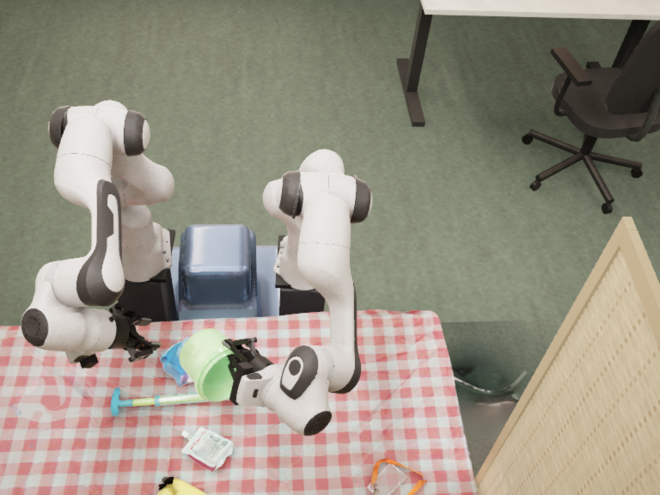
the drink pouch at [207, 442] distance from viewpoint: 1.77 metres
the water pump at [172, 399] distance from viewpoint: 1.85 metres
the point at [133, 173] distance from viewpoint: 1.80 metres
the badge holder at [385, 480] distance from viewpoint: 1.77 metres
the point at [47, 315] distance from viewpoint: 1.31 metres
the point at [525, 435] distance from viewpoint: 1.49 metres
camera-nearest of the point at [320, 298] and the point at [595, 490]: The point at [595, 490]
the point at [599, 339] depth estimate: 1.17 metres
